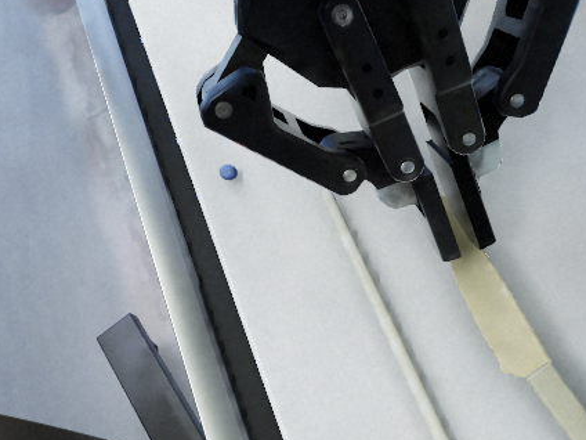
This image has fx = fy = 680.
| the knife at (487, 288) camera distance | 0.256 m |
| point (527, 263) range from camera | 0.277 m |
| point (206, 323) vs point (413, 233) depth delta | 0.057 m |
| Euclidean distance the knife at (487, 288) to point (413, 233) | 0.042 m |
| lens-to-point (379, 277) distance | 0.286 m |
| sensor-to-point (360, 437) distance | 0.267 m |
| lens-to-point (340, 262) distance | 0.291 m |
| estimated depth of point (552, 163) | 0.289 m |
